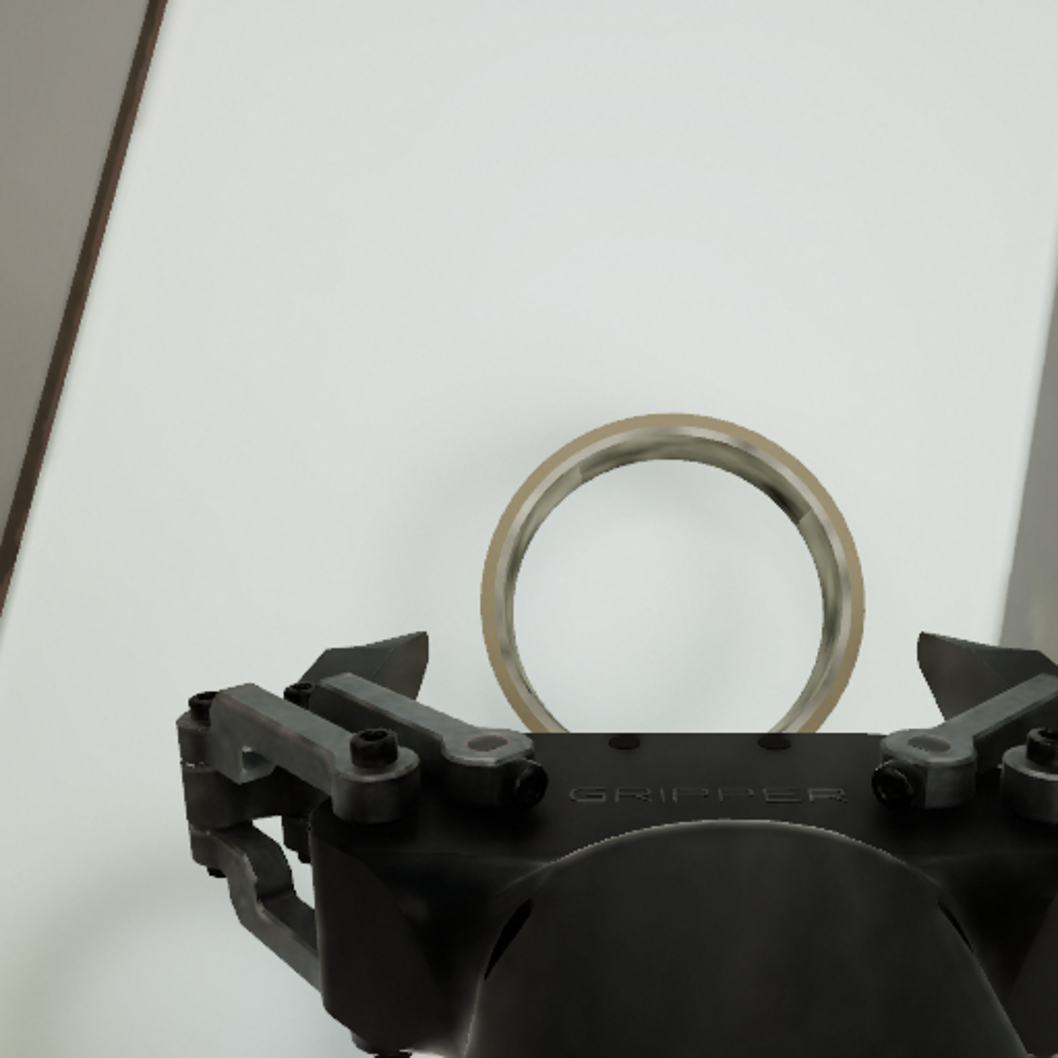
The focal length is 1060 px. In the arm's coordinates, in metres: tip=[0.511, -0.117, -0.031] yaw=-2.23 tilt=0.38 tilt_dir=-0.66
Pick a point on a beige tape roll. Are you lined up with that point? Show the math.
Beige tape roll: pixel (533, 504)
Where the gripper would land: (665, 634)
Offset right in the picture ≈ -0.031 m
Offset up in the picture ≈ 0.027 m
Picture right, in the arm's axes = (cos(yaw), sin(yaw)) = (cos(-2.23), sin(-2.23)) = (-0.612, -0.790)
Picture up, in the arm's axes = (-sin(yaw), cos(yaw)) = (0.790, -0.612)
Move = offset right × picture right + offset up × picture up = -0.031 × (-0.612, -0.790) + 0.027 × (0.790, -0.612) = (0.040, 0.008) m
Target = tip + move = (0.511, -0.117) + (0.040, 0.008) = (0.551, -0.109) m
Distance to move = √(0.040² + 0.008²) = 0.041 m
Lined up (within 0.02 m)? 0.041 ≥ 0.02, so no
